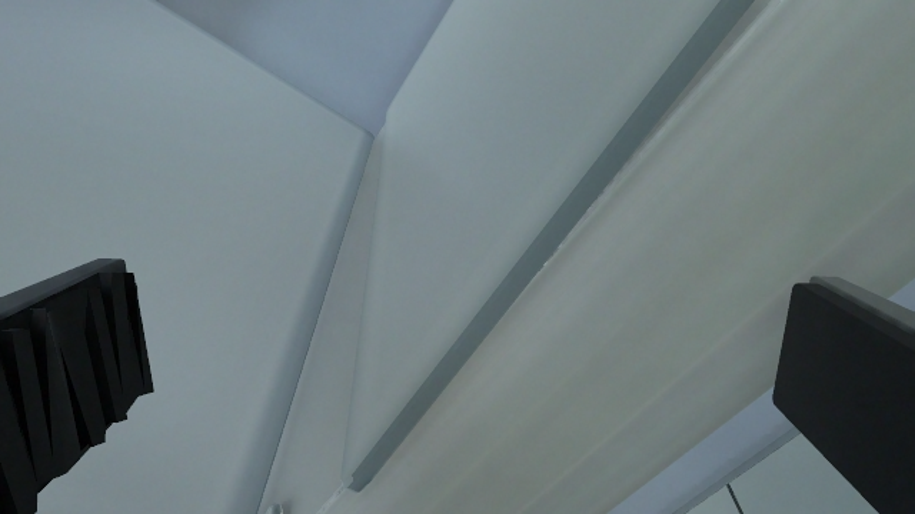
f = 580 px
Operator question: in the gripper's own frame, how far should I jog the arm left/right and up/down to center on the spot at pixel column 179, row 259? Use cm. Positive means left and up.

12.9, -3.6

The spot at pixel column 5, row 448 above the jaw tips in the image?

no

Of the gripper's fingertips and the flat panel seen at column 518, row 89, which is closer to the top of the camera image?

the flat panel seen at column 518, row 89

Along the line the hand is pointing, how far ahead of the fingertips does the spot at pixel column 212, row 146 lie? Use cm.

26.2

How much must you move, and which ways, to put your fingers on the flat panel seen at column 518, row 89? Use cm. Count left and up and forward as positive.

-1.4, 3.5, 9.1

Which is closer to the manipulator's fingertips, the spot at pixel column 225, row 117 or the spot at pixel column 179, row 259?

spot at pixel column 179, row 259

